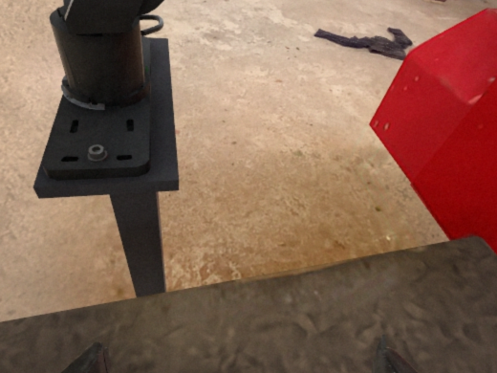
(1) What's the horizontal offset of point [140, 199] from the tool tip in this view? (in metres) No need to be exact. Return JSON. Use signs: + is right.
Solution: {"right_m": -0.12}
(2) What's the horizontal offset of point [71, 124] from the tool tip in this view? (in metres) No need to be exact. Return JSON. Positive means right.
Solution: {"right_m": -0.13}
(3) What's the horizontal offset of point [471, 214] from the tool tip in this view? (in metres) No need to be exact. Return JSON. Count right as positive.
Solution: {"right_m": 0.25}
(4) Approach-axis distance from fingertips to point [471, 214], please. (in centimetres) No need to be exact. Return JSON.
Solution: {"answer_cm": 25}
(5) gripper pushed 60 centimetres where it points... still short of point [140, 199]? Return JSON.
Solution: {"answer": false}
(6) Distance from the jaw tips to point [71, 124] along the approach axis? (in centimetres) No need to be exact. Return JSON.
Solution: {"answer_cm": 16}
